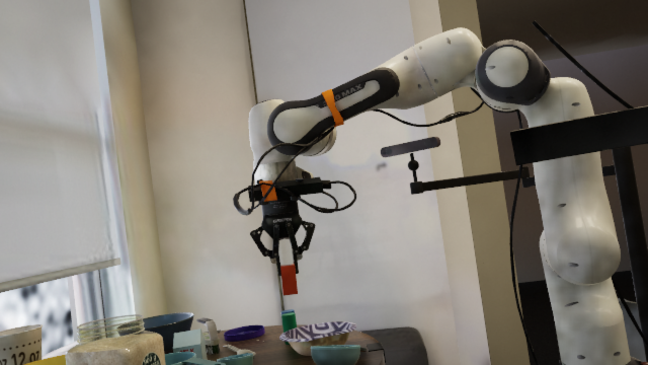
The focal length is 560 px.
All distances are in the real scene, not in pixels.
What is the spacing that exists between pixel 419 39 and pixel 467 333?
1.399 meters

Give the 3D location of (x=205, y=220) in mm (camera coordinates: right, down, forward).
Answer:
(-589, 188, 2786)

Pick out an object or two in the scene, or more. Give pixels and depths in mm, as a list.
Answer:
- white patterned bowl [335, 336]: 1037 mm
- purple lid [259, 329]: 1343 mm
- scrub brush [210, 342]: 1168 mm

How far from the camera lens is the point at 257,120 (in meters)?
1.142

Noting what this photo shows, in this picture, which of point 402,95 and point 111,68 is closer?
point 402,95

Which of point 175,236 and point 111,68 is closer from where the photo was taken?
point 111,68

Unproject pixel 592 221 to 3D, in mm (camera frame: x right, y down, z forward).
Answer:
(427, 62, 893)

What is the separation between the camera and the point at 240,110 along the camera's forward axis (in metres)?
2.781

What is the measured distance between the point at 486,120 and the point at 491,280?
2.442 feet

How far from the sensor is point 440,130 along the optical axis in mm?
2656

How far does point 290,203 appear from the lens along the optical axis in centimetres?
114.0

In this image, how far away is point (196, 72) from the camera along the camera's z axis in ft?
9.238

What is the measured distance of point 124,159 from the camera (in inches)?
100.76

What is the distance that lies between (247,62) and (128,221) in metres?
0.954

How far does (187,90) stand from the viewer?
9.248 feet

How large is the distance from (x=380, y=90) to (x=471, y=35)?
195 mm

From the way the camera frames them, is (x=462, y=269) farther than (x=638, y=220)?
Yes

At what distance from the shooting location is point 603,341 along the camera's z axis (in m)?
0.925
